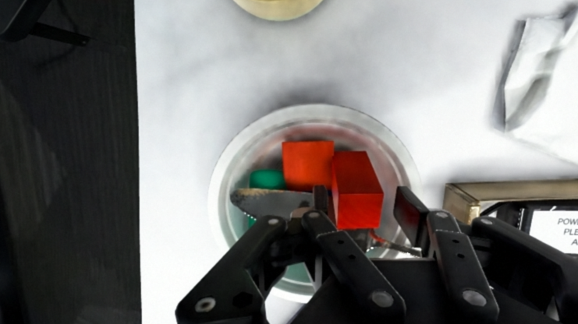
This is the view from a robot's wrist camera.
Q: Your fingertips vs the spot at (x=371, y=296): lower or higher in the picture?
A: higher
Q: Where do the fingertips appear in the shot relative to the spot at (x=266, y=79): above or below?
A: below
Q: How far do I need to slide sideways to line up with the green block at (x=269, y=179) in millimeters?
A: left: 62mm
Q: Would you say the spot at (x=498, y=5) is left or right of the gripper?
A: right
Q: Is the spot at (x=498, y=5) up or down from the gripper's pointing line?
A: up
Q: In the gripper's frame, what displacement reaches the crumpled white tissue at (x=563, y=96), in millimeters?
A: right: 167mm; up: 59mm; forward: 56mm
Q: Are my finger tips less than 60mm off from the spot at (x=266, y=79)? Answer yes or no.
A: no
